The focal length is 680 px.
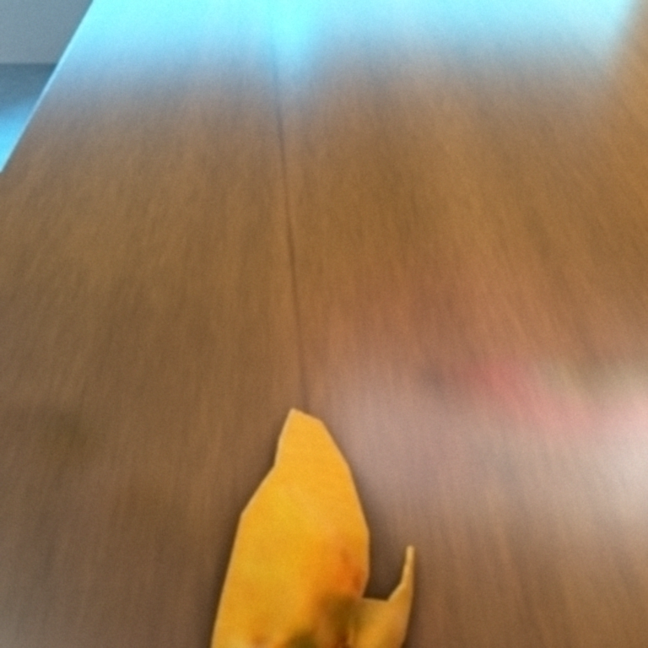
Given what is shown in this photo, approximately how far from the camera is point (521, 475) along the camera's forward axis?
0.228m

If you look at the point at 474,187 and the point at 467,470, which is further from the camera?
the point at 474,187

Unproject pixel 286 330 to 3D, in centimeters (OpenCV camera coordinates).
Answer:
(-1.5, 0.3, 27.6)

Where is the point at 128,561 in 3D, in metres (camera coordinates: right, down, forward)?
(-0.059, 0.071, 0.205)

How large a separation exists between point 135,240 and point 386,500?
0.566 ft

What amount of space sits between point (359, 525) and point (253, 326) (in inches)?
4.16

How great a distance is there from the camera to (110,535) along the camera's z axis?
211mm

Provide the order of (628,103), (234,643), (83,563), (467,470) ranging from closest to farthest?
1. (234,643)
2. (83,563)
3. (467,470)
4. (628,103)

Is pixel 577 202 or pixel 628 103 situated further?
pixel 628 103

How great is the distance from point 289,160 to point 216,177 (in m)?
0.041

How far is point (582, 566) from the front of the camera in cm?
20.6

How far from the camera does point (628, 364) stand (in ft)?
0.867

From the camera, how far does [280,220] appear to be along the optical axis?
0.328 metres

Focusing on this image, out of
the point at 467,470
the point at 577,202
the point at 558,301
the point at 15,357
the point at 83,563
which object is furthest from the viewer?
the point at 577,202

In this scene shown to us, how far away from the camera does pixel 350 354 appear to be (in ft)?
0.874

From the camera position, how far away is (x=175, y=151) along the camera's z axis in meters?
0.372

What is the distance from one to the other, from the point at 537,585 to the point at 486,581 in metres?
0.015

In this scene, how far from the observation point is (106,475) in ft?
0.743

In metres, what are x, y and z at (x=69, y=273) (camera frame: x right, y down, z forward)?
(-0.111, -0.022, 0.299)

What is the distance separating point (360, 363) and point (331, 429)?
0.034 meters

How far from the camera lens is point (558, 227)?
1.073 ft

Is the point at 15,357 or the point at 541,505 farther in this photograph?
the point at 15,357

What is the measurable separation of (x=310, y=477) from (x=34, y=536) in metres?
0.088
